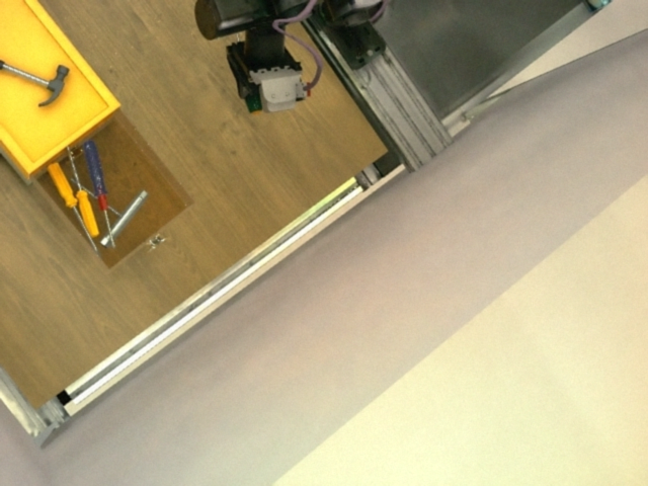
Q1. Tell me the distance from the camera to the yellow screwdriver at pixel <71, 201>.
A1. 1.56 m

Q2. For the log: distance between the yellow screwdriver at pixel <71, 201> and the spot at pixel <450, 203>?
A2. 0.56 m

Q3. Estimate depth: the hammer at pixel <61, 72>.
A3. 1.51 m

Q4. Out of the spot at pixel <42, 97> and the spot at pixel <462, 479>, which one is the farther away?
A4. the spot at pixel <462, 479>

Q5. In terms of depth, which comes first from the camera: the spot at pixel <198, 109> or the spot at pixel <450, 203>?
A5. the spot at pixel <450, 203>

